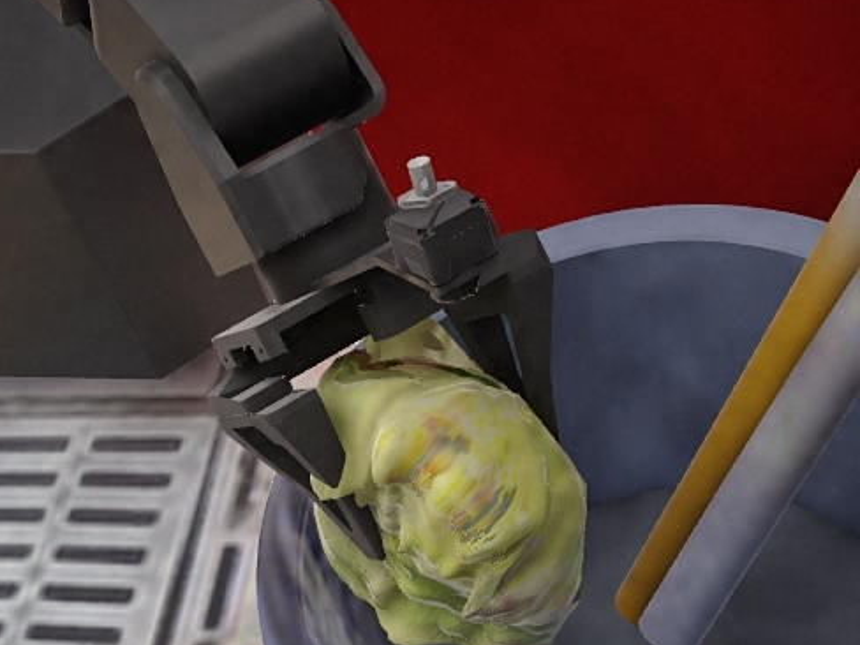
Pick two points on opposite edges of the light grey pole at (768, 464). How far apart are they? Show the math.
True size ≈ 2.8 cm
Edge pixels: (744, 449), (801, 486)
Size in pixels = √((801 - 744)² + (486 - 449)²) = 68 px
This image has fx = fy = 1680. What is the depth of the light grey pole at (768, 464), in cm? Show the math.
Distance from the camera = focal length · true size / size in pixels = 1680 · 2.8 / 68 = 69.2 cm
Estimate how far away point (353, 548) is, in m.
0.650
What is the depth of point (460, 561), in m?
0.592
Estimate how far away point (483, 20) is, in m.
0.783
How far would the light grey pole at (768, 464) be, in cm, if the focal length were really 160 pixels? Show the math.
Distance from the camera = focal length · true size / size in pixels = 160 · 2.8 / 68 = 6.6 cm
